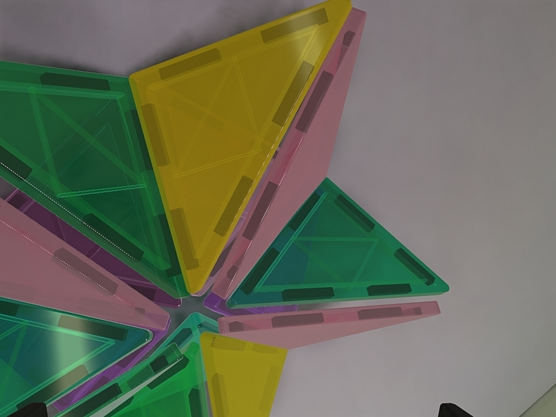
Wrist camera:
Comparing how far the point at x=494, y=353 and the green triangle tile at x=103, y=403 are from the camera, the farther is the point at x=494, y=353.
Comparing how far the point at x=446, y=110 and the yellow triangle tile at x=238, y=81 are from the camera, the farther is the point at x=446, y=110.
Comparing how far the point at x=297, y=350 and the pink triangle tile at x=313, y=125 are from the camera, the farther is the point at x=297, y=350.
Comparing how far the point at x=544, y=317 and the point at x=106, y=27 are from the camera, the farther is the point at x=544, y=317.
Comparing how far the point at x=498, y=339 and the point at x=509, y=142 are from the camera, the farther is the point at x=498, y=339.
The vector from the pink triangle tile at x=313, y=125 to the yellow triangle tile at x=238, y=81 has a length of 2.7 centimeters.
